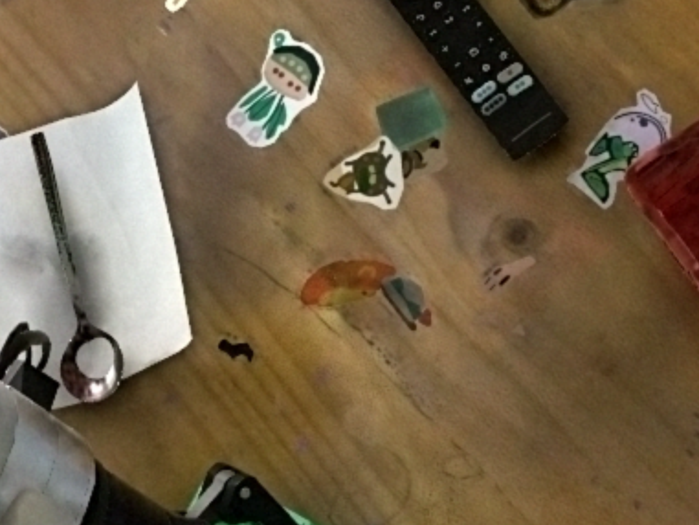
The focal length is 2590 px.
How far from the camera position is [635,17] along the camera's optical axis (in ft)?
4.53

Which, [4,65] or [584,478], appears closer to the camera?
[584,478]

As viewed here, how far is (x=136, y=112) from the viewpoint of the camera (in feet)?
4.59

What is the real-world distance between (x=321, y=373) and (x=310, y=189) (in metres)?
0.10

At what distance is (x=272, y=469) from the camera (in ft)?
4.45

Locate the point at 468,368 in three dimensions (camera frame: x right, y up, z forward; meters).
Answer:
(0.062, -0.055, 1.350)

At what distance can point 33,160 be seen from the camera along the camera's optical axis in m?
1.42

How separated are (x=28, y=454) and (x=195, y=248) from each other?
13.14 inches

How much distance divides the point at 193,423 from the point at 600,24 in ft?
0.99

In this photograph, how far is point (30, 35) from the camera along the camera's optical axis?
1.44 meters

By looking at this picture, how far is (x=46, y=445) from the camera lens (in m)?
1.08

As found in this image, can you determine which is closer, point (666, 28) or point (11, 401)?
point (11, 401)

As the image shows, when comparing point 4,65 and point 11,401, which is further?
point 4,65

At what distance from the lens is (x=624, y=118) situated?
1.37m

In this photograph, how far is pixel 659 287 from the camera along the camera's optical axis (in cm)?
134.3

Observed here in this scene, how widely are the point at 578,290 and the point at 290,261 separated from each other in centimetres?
15.4

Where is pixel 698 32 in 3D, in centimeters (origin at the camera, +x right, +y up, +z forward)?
(18.4, 12.1, 137.3)
